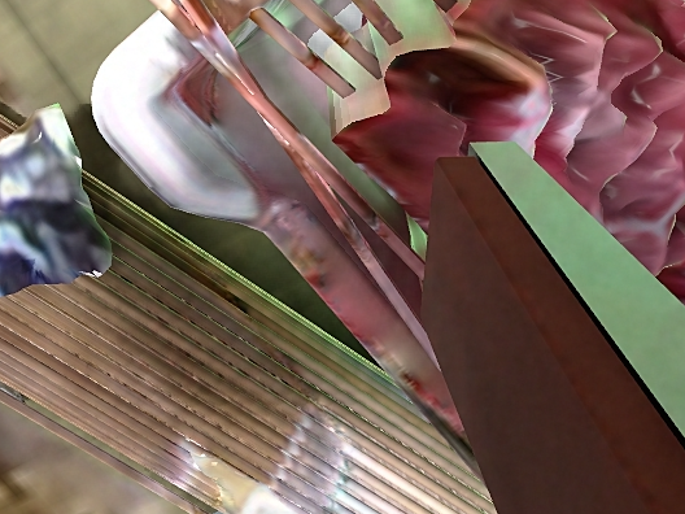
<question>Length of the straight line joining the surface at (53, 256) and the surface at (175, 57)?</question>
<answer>2.7 inches</answer>
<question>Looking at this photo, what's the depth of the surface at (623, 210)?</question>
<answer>7.7 inches</answer>
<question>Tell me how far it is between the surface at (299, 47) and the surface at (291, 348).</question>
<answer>3.8 inches</answer>
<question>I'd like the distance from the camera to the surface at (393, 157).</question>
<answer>7.2 inches</answer>
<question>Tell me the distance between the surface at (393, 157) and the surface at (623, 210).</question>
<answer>1.9 inches</answer>
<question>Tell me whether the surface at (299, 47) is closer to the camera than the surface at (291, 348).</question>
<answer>yes</answer>
